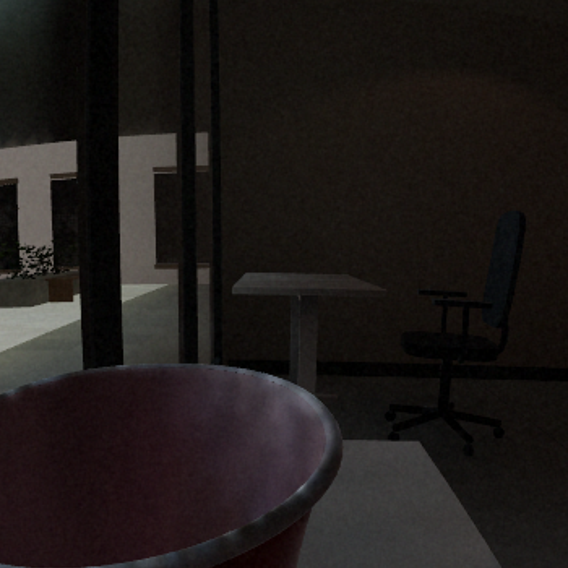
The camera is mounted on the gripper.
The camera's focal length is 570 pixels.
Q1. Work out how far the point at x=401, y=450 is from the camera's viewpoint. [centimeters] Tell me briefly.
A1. Relative to the camera, the point at x=401, y=450 sits at a depth of 44 cm.

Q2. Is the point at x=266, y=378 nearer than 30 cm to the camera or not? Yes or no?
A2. Yes

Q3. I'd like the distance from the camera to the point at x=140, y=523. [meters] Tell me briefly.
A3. The distance between the lens and the point at x=140, y=523 is 0.15 m.

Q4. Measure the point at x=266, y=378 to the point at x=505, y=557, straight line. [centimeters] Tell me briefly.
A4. distance from the point at x=266, y=378 to the point at x=505, y=557 is roughly 177 cm

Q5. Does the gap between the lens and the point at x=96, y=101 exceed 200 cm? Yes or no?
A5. No

